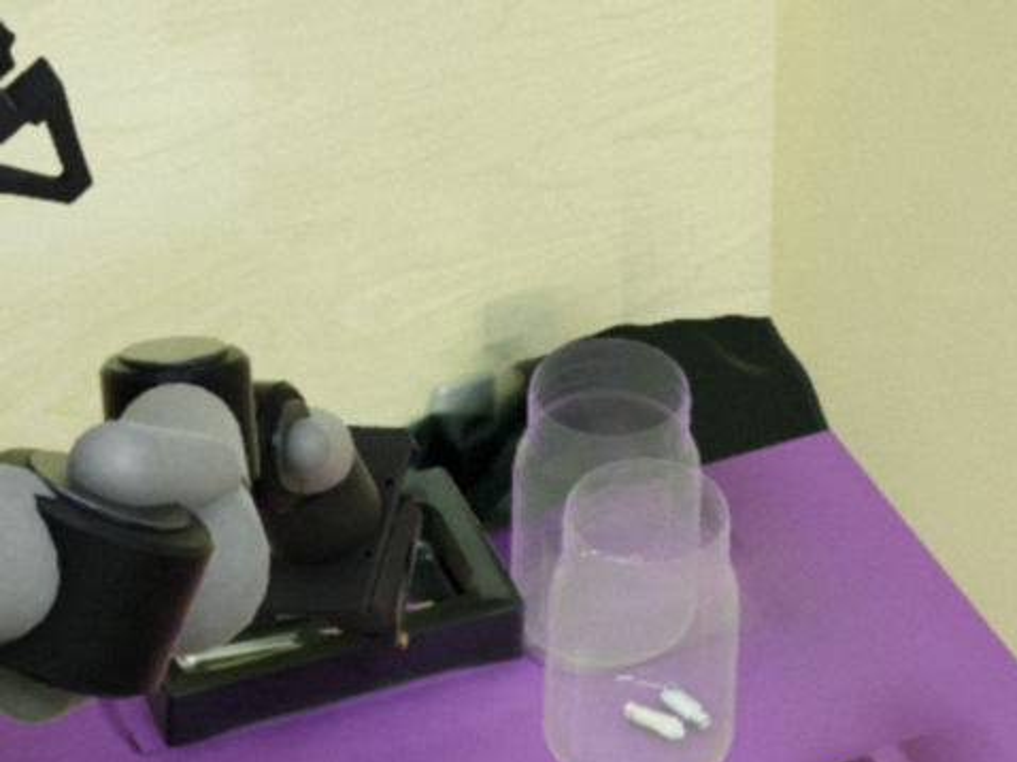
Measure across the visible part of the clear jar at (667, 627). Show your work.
True span ≈ 9.0 cm
Edges: (546, 622), (738, 631)
Span in pixels = √((738 - 546)² + (631 - 622)²) = 192 px
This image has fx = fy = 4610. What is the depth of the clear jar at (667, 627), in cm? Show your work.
Distance from the camera = focal length · true span / span in pixels = 4610 · 9.0 / 192 = 216.1 cm
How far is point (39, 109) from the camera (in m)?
1.919
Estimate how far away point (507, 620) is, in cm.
226.9
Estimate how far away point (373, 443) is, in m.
2.130
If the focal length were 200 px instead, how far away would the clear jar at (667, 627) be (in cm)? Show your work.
Distance from the camera = focal length · true span / span in pixels = 200 · 9.0 / 192 = 9.4 cm
